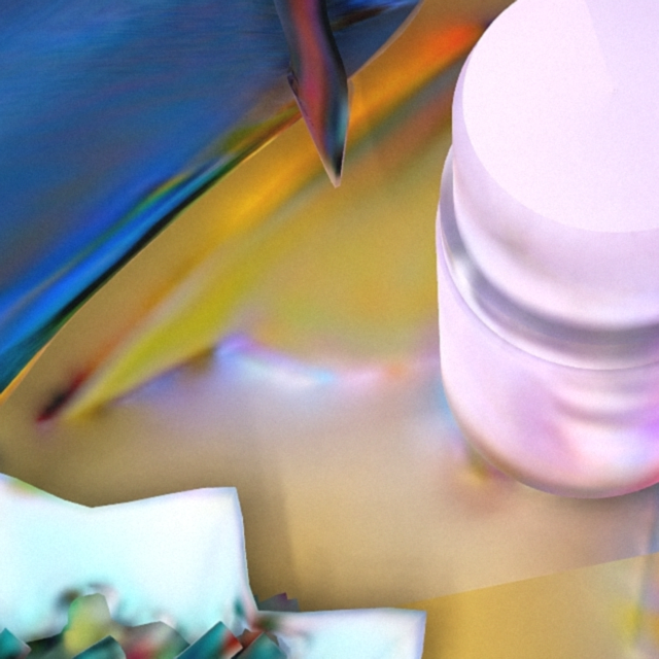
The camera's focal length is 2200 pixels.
Work out which of point (107, 144) and point (552, 204) is closer to the camera.
Answer: point (552, 204)
Taking point (629, 100) as the reference, how far behind it is the pink bottle at (545, 438) in depth, in millimetres? Just the number.
Answer: 68
Need depth of point (101, 173) from the camera. (in millimetres) Just the number.
Answer: 479
What's the range from the camera to point (534, 484), in millimetres? Just the number.
Answer: 484
In the actual world, the pink bottle at (545, 438) is how far from point (101, 173), in millimetres? Just the number.
Answer: 112
Say the depth of point (42, 300). (in millimetres) Just the number.
Answer: 484
Does point (170, 646) lie beyond 800 mm of the camera?
Answer: no
